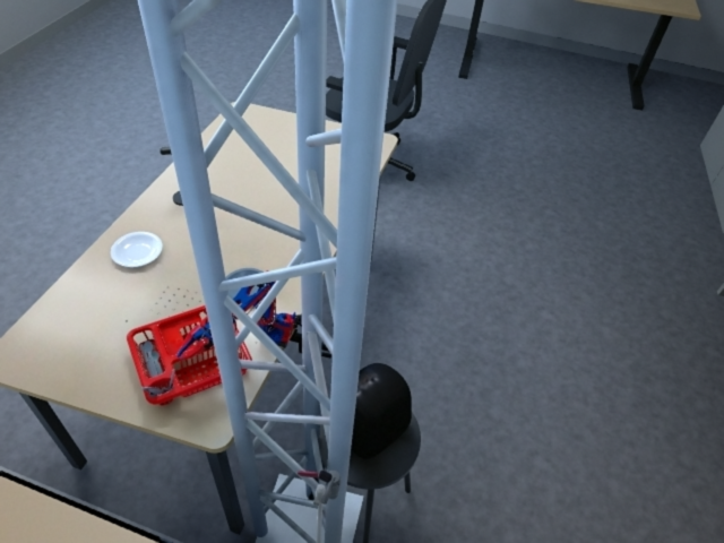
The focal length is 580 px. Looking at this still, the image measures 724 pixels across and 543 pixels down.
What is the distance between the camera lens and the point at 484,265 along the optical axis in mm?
3122

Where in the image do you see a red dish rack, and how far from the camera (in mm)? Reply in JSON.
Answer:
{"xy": [166, 327], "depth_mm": 1768}

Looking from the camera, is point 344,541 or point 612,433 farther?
point 612,433

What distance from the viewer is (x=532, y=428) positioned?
8.168 feet

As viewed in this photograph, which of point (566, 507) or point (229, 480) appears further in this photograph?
point (566, 507)

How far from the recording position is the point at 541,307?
2.949 meters

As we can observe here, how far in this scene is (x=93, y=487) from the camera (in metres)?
2.212

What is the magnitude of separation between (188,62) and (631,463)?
2.377m

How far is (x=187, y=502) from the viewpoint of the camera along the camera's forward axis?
2.194 metres

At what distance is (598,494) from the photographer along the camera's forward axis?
90.95 inches

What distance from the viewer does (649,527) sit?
2235 mm

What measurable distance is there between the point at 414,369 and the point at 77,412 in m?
1.446

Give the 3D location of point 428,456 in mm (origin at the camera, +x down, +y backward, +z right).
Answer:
(755, -2375, 270)

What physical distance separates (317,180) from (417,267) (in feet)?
6.754

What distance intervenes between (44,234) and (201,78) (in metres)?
2.734

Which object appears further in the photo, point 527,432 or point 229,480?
point 527,432

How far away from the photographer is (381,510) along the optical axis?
2217mm

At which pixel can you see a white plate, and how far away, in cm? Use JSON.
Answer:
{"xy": [130, 256], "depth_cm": 201.5}

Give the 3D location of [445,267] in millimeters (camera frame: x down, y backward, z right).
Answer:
(-21, -3094, 442)
